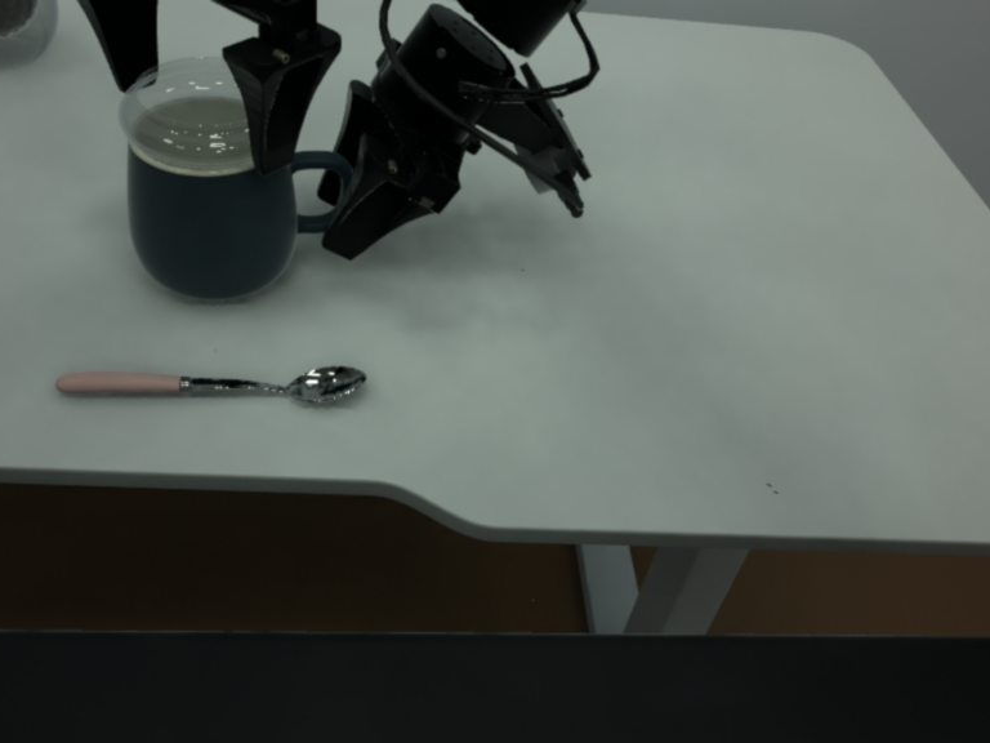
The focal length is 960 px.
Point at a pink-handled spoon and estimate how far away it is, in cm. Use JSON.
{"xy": [346, 378], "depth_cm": 50.1}
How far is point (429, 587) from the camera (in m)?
1.306
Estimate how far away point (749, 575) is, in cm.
137.6
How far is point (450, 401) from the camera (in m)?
0.506
